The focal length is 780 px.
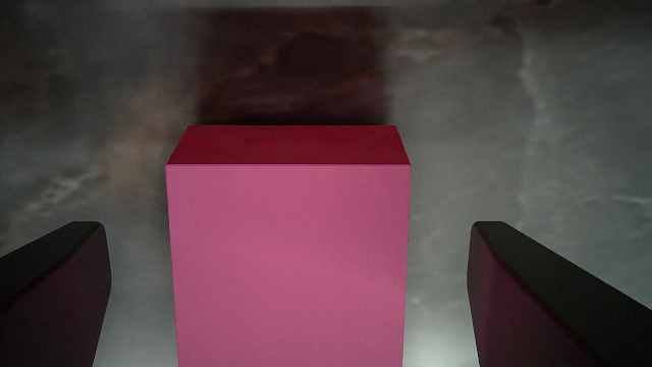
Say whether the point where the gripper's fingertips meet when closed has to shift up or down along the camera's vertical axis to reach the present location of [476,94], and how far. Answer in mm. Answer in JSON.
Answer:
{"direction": "up", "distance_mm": 24}

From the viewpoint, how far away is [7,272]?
0.281 feet

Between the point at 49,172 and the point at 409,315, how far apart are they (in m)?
0.064

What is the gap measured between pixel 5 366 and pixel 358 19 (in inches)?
2.73

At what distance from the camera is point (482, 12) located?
11.8cm

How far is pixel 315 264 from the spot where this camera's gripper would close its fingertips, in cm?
0.5

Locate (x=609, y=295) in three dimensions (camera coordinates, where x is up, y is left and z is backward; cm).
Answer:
(-1.1, -2.9, -8.0)

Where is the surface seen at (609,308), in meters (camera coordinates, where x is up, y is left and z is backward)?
(-0.012, -0.028, -0.077)

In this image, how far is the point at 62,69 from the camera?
120mm

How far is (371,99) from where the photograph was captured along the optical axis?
12.2cm

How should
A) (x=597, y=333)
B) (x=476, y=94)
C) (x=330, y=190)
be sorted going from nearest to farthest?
(x=597, y=333), (x=330, y=190), (x=476, y=94)

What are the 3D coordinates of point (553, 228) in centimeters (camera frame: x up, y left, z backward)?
(-0.8, -3.8, -13.0)

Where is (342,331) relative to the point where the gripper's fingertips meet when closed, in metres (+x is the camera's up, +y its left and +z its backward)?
(-0.010, -0.007, 0.000)

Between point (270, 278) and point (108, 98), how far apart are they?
40 mm

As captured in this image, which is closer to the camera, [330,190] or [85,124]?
[330,190]

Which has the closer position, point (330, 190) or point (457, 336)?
point (330, 190)

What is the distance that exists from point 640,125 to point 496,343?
5.2 centimetres

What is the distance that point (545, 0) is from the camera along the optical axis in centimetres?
11.8

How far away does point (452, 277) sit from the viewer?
5.23 inches

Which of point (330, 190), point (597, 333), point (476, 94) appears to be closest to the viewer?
point (597, 333)

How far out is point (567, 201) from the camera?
129 mm

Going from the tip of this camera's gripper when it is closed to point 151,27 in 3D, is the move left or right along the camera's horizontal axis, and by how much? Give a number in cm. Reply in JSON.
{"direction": "left", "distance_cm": 2.1}

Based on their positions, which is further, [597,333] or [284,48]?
[284,48]

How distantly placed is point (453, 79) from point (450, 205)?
0.83 inches

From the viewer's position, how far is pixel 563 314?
75 millimetres

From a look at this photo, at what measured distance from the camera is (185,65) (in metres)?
0.120
